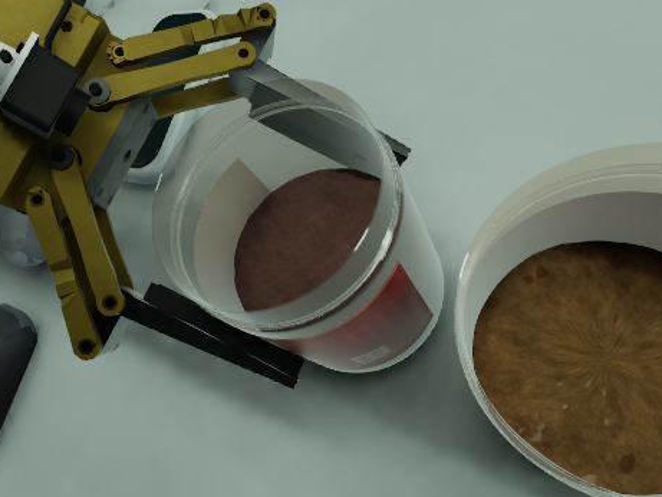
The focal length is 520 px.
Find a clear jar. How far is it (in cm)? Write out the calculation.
Location: (263, 214)
Edge pixels: (228, 97), (348, 371)
Size in pixels = √((348 - 228)² + (371 - 97)²) = 299 px
Actual size ≈ 12.0 cm
Depth = focal length · actual size / size in pixels = 520 · 12.0 / 299 = 20.9 cm
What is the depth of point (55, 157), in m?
0.195
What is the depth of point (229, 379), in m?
0.280
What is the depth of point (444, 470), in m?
0.223
